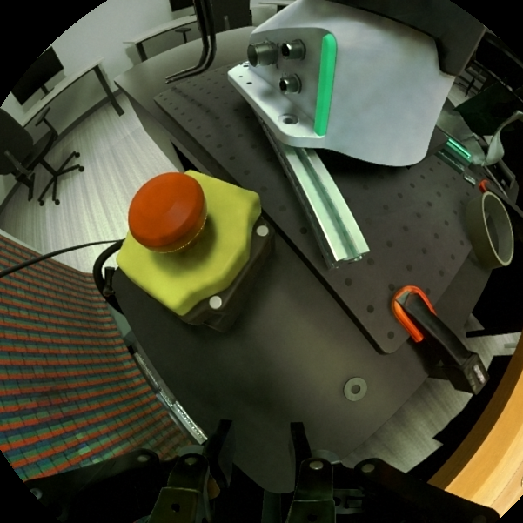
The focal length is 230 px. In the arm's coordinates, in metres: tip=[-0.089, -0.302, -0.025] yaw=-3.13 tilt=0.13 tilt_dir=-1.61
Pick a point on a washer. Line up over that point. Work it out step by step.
Washer: pixel (360, 392)
Where the gripper would land: (265, 413)
Error right in the image ≈ 0.070 m
Error up in the image ≈ 0.014 m
Image right, in the arm's axes = (cos(yaw), sin(yaw)) = (cos(-3.13), sin(-3.13)) = (-1.000, -0.012)
Image up, in the arm's axes = (-sin(yaw), cos(yaw)) = (0.012, -1.000)
Move = error right × image right + error up × image up = 0.070 × (-1.000, -0.012) + 0.014 × (0.012, -1.000) = (-0.070, -0.015) m
Target = tip + move = (-0.089, -0.302) + (-0.070, -0.015) = (-0.159, -0.317) m
Distance to move = √((-0.070)² + (-0.015)²) = 0.072 m
Already lined up (within 0.02 m)? 0.072 ≥ 0.02, so no
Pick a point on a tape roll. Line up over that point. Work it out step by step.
Tape roll: pixel (478, 235)
Where the gripper would land: (265, 413)
Error right in the image ≈ 0.205 m
Error up in the image ≈ 0.139 m
Image right, in the arm's axes = (cos(yaw), sin(yaw)) = (cos(-3.13), sin(-3.13)) = (-1.000, -0.012)
Image up, in the arm's axes = (-sin(yaw), cos(yaw)) = (0.012, -1.000)
Move = error right × image right + error up × image up = 0.205 × (-1.000, -0.012) + 0.139 × (0.012, -1.000) = (-0.203, -0.141) m
Target = tip + move = (-0.089, -0.302) + (-0.203, -0.141) = (-0.292, -0.443) m
Distance to move = √((-0.203)² + (-0.141)²) = 0.247 m
Already lined up (within 0.02 m)? 0.247 ≥ 0.02, so no
